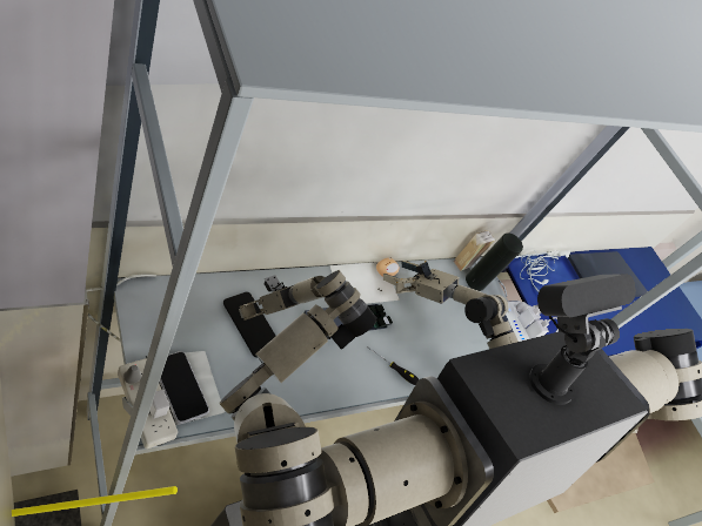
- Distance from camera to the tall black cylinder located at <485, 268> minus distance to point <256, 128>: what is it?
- 1.8 ft
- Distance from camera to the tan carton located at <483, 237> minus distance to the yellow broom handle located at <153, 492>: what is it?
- 1.8 ft
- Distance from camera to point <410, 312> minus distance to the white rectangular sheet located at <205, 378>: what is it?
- 1.1 ft
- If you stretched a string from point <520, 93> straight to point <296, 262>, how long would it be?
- 3.2 ft
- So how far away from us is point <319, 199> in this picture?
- 4.6 ft
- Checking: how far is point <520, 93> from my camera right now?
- 2.2 ft
